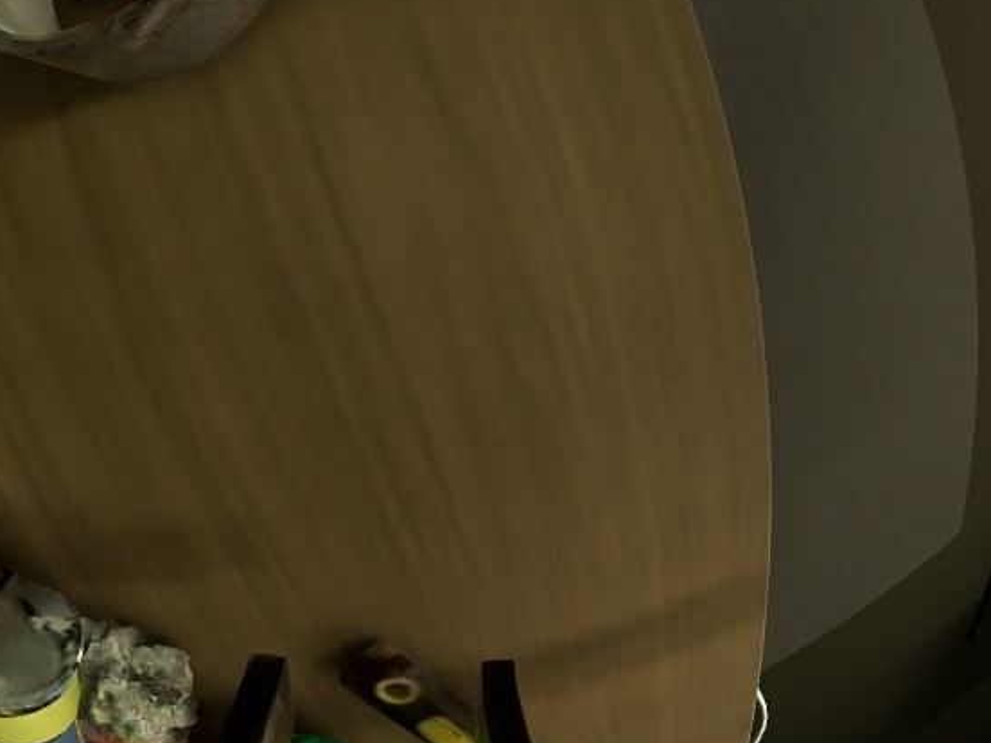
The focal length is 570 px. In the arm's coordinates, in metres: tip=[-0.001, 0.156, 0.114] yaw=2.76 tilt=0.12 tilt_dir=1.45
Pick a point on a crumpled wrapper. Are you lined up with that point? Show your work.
Crumpled wrapper: at (115, 668)
Where the gripper would land: (388, 511)
Gap right in the image ≈ -0.111 m
Gap up in the image ≈ -0.073 m
Image right, in the arm's axes = (cos(yaw), sin(yaw)) = (cos(2.76), sin(2.76)) = (-0.928, 0.372)
Image up, in the arm's axes = (-sin(yaw), cos(yaw)) = (-0.372, -0.928)
Move = gap right × image right + gap up × image up = -0.111 × (-0.928, 0.372) + (-0.073) × (-0.372, -0.928) = (0.130, 0.026) m
Goal = tip + move = (-0.001, 0.156) + (0.130, 0.026) = (0.129, 0.182) m
Distance to move = √(0.130² + 0.026²) = 0.133 m
Lined up (within 0.02 m)? 0.133 ≥ 0.02, so no
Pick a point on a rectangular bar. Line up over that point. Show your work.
Rectangular bar: at (447, 725)
Where the gripper would land: (388, 511)
Gap right in the image ≈ 0.021 m
Gap up in the image ≈ -0.100 m
Image right, in the arm's axes = (cos(yaw), sin(yaw)) = (cos(2.76), sin(2.76)) = (-0.928, 0.372)
Image up, in the arm's axes = (-sin(yaw), cos(yaw)) = (-0.372, -0.928)
Move = gap right × image right + gap up × image up = 0.021 × (-0.928, 0.372) + (-0.100) × (-0.372, -0.928) = (0.018, 0.101) m
Goal = tip + move = (-0.001, 0.156) + (0.018, 0.101) = (0.017, 0.257) m
Distance to move = √(0.018² + 0.101²) = 0.103 m
Lined up to begin with (within 0.02 m)? 0.103 ≥ 0.02, so no
